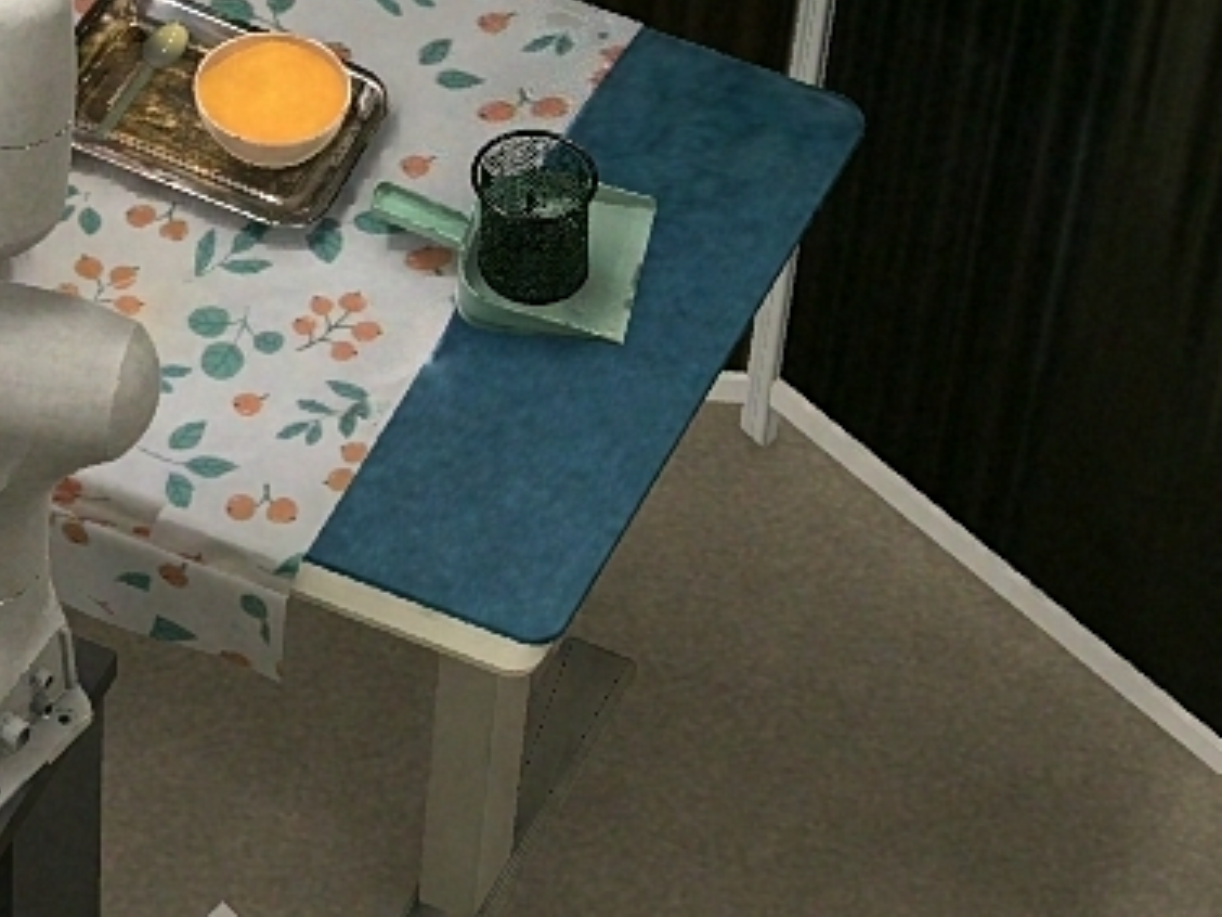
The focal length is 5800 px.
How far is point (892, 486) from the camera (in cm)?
506.0
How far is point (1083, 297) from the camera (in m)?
4.72
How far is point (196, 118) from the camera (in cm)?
441.6
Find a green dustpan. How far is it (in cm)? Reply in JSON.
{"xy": [622, 245], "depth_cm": 435.0}
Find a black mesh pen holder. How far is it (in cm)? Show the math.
Position in the image: (537, 255)
Edges: (534, 130), (534, 304)
Apparent span = 304 − 130 = 174 px
True span ≈ 13.0 cm
Distance = focal length × true span / apparent span = 5800 × 13.0 / 174 = 433.3 cm
